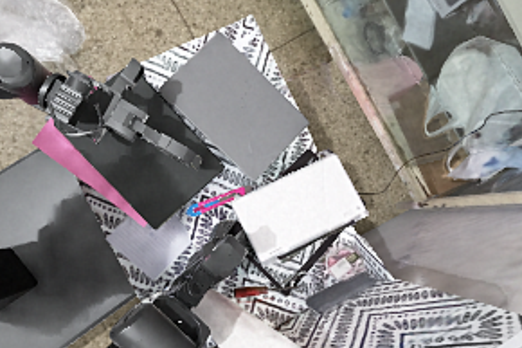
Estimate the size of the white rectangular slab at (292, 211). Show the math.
Actual size ≈ 31.0 cm
Edges: (246, 235), (350, 183)
Apparent size = √((350 - 246)² + (235 - 183)²) = 116 px
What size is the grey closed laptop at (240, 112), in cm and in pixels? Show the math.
Actual size ≈ 32.4 cm
Edges: (188, 59), (281, 153)
Apparent size = √((281 - 188)² + (153 - 59)²) = 132 px
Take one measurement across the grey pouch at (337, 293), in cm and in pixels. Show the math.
Actual size ≈ 17.6 cm
Edges: (309, 307), (372, 276)
Apparent size = √((372 - 309)² + (307 - 276)²) = 70 px
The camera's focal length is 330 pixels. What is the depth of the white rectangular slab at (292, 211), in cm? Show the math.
Distance from the camera = focal length × actual size / apparent size = 330 × 31.0 / 116 = 88.2 cm
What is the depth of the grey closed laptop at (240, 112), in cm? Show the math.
Distance from the camera = focal length × actual size / apparent size = 330 × 32.4 / 132 = 81.0 cm
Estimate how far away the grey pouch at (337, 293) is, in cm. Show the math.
Distance from the camera = focal length × actual size / apparent size = 330 × 17.6 / 70 = 83.0 cm
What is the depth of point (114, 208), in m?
0.834
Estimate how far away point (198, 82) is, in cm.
81.0
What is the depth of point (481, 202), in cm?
117.2
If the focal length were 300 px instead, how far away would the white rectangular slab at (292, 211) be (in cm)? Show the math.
Distance from the camera = focal length × actual size / apparent size = 300 × 31.0 / 116 = 80.2 cm
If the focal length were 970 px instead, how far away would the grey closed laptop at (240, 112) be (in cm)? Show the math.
Distance from the camera = focal length × actual size / apparent size = 970 × 32.4 / 132 = 238.1 cm
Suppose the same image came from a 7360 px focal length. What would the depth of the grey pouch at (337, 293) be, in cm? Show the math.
Distance from the camera = focal length × actual size / apparent size = 7360 × 17.6 / 70 = 1850.5 cm
